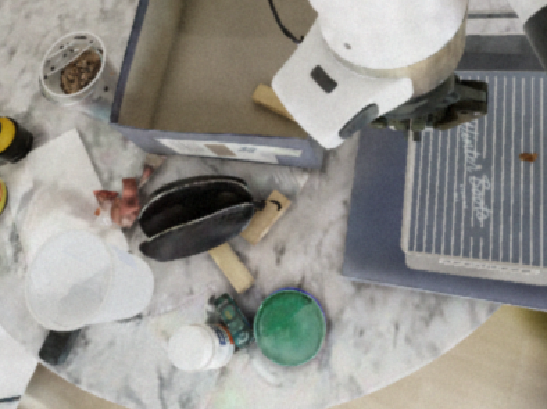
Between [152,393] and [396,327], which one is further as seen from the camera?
[152,393]

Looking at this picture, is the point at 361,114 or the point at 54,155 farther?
the point at 54,155

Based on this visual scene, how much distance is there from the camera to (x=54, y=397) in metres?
1.502

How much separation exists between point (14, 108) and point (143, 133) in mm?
334

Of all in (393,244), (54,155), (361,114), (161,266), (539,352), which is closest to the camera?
(361,114)

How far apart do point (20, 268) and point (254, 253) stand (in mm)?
364

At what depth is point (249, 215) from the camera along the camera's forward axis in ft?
2.149

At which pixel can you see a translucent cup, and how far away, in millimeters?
(67,280), 665 millimeters

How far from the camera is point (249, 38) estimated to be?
2.508 feet

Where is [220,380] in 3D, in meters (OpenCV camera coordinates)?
(-0.068, 0.219, 0.663)

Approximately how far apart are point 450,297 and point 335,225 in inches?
6.33

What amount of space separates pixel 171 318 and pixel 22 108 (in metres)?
0.446

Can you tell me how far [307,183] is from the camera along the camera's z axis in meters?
0.695

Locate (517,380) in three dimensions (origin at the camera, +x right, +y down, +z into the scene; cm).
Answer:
(56.7, 40.7, 125.6)

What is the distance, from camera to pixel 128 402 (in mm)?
682

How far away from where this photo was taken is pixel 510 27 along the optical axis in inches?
26.81

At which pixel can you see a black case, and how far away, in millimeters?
(181, 216), 691 millimeters

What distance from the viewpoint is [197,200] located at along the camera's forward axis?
679mm

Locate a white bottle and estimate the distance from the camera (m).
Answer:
(192, 344), 0.586 m

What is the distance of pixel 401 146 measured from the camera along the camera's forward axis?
0.647 meters
